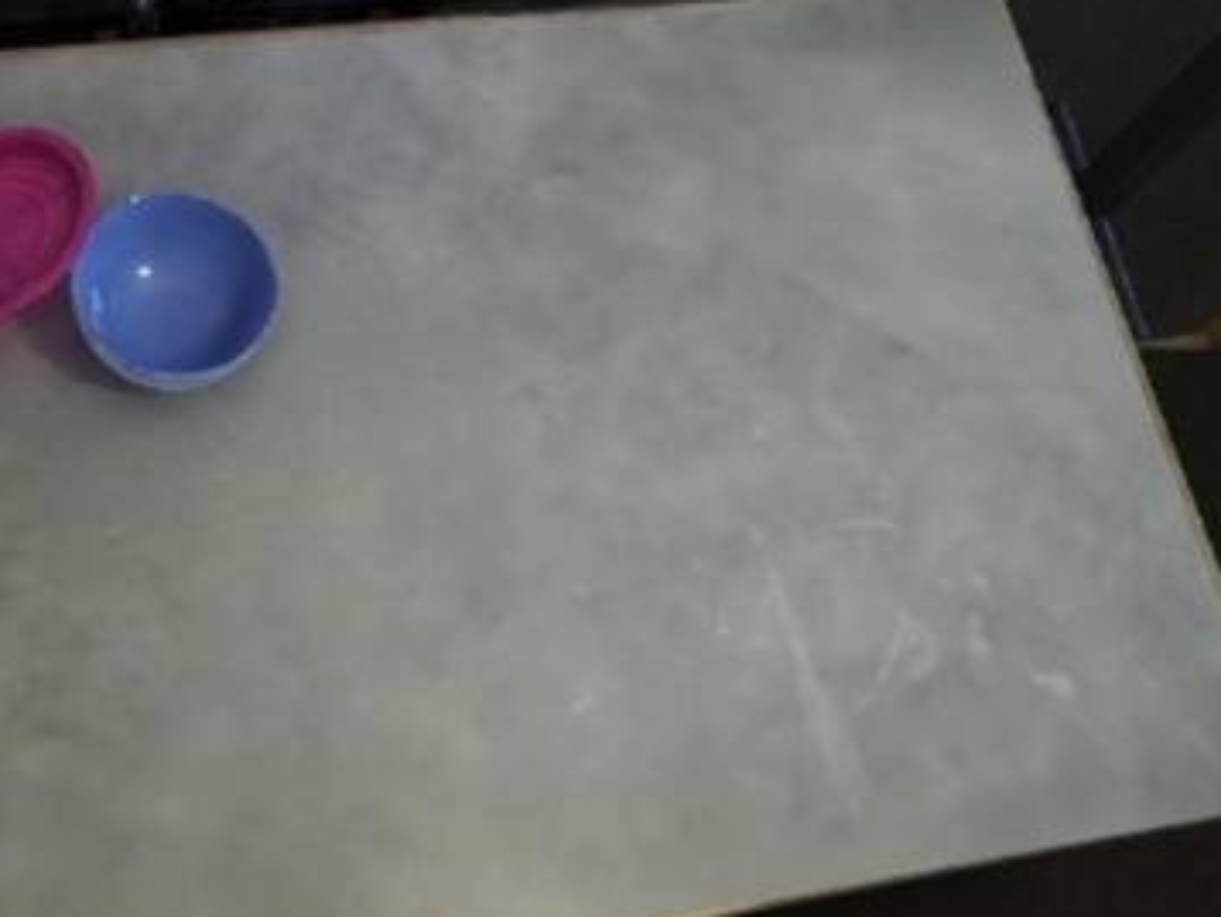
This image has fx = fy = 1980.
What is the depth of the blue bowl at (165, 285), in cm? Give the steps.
Real size ≈ 14.6 cm
Edge pixels: (99, 216), (242, 358)
Apparent size = √((242 - 99)² + (358 - 216)²) = 202 px
Distance from the camera = focal length · real size / apparent size = 1980 · 14.6 / 202 = 143.1 cm
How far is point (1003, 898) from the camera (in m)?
2.24
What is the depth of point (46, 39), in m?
2.45
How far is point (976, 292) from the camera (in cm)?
163.2
